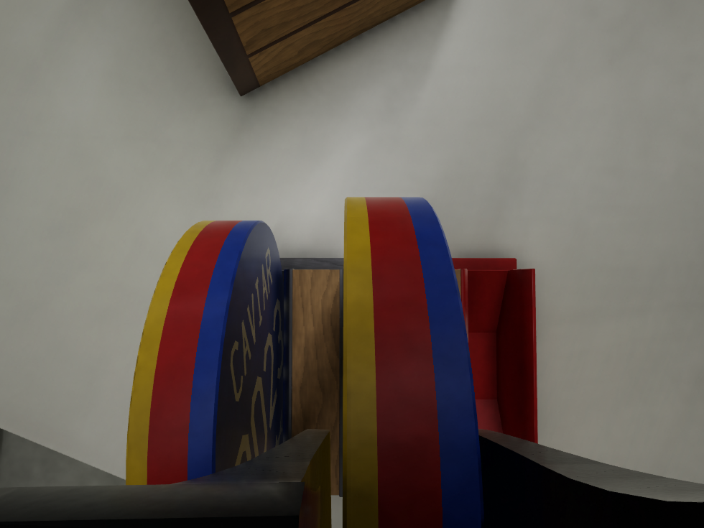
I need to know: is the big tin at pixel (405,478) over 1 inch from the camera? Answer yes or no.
yes

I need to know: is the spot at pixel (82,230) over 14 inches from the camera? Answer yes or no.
no

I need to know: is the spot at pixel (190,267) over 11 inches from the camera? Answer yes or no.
no

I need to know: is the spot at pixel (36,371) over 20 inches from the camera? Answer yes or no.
no

